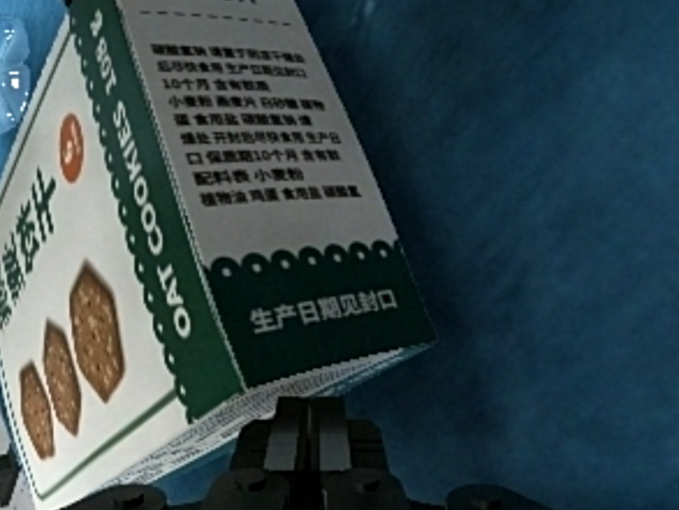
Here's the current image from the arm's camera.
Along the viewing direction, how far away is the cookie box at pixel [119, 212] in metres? Approximately 0.146 meters.
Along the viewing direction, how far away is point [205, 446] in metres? Approximately 0.195 meters.
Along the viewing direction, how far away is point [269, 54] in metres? Approximately 0.157 meters.
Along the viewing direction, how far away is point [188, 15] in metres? Approximately 0.149 meters.
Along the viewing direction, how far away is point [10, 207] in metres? Approximately 0.208 meters.
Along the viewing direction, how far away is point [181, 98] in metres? Approximately 0.138 meters.
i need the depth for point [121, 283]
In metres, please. About 0.148 meters from the camera.
